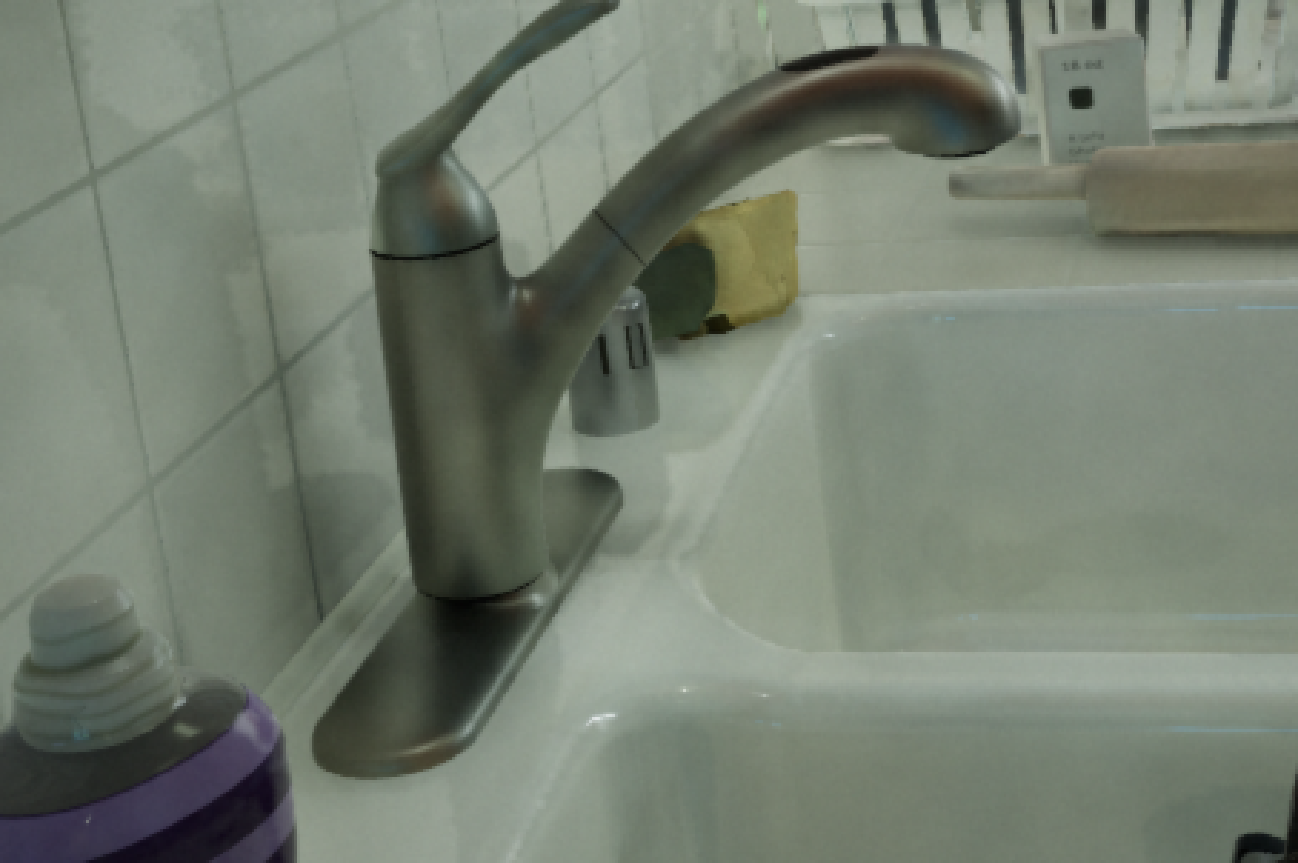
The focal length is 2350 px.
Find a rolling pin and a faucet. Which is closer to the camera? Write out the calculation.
Rolling pin: pixel (1273, 187), depth ≈ 129.4 cm
Faucet: pixel (441, 204), depth ≈ 89.1 cm
Depths: 89.1 < 129.4
Answer: faucet
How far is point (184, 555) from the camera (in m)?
0.831
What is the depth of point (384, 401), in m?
1.011
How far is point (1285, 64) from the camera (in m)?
1.544
